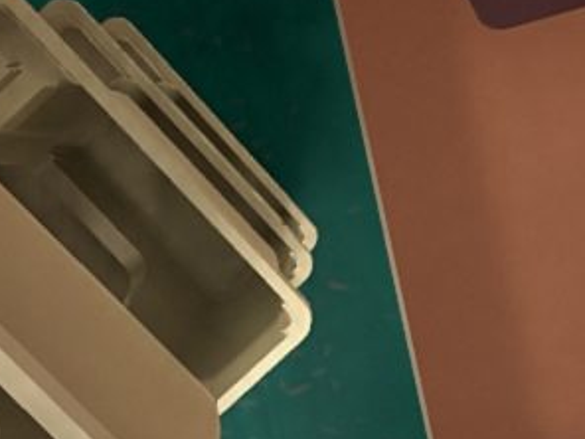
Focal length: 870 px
Work out whether pixel (196, 200) or pixel (48, 222) is the more distant one.
Pixel (48, 222)
Give me the depth of pixel (20, 8). I need it in cm.
24.6 centimetres
checking depth order, pixel (172, 82) or pixel (170, 392) nearer the camera?
Pixel (170, 392)
